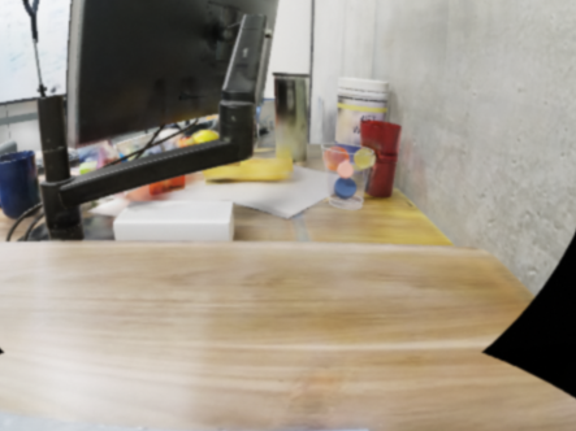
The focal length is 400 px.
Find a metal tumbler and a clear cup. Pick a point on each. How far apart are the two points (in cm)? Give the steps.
Metal tumbler: at (290, 127), depth ≈ 86.6 cm
Clear cup: at (346, 157), depth ≈ 58.3 cm
Gap across the image ≈ 15.9 cm
Depth gap = 86.6 − 58.3 = 28.3 cm
Straight-line distance = √(gap across the image² + depth gap²) = √(15.9² + 28.3²) = 32.5 cm
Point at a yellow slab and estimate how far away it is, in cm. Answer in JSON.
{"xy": [278, 172], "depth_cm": 78.0}
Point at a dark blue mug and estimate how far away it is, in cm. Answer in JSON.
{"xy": [24, 183], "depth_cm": 57.6}
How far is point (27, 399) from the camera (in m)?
0.221
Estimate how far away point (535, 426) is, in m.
0.194
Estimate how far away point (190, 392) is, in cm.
23.5
